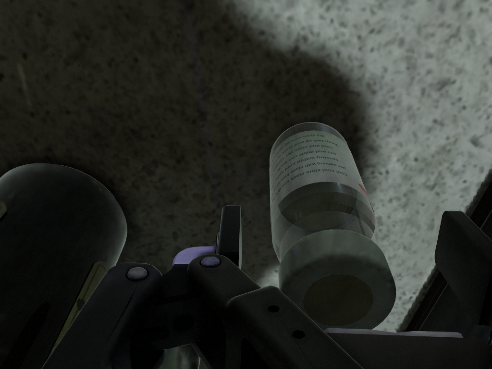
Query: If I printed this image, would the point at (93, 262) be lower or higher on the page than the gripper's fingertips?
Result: In the image, the point at (93, 262) appears lower than the gripper's fingertips.
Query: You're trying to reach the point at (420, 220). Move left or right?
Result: It's right for the point at (420, 220).
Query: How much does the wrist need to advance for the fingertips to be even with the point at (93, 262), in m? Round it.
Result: 0.04 metres ahead.
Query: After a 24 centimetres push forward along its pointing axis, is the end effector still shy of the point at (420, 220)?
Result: No
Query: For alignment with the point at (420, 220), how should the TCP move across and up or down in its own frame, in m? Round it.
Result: It's 0.07 metres right and 0.05 metres down in the gripper's frame.
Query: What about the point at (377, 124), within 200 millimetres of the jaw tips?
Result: Yes
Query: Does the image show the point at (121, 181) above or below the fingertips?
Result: The point at (121, 181) appears above the fingertips in the image.
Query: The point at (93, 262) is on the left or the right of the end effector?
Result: For the point at (93, 262), it's left.
